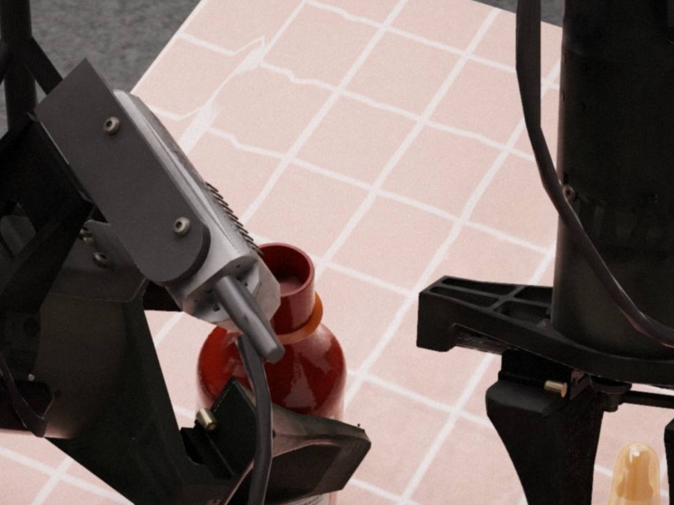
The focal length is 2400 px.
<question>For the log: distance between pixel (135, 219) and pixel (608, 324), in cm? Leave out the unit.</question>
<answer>14.8</answer>
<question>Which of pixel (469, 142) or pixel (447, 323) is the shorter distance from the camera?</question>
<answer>pixel (447, 323)</answer>
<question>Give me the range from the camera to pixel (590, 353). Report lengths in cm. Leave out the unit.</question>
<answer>71.7</answer>
